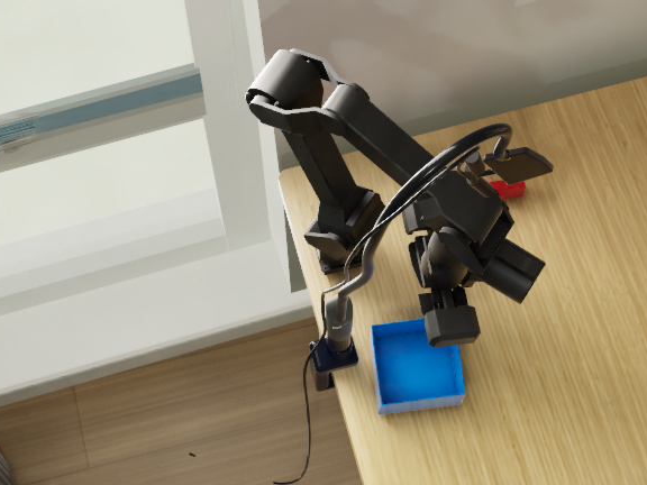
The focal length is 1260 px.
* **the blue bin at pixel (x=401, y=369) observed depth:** 1.65 meters
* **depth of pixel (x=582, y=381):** 1.64 meters
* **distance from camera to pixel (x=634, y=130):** 1.79 meters
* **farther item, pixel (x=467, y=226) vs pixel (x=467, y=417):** pixel (x=467, y=417)
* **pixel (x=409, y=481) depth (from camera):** 1.59 meters
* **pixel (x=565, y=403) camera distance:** 1.63 meters
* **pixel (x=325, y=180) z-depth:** 1.49 meters
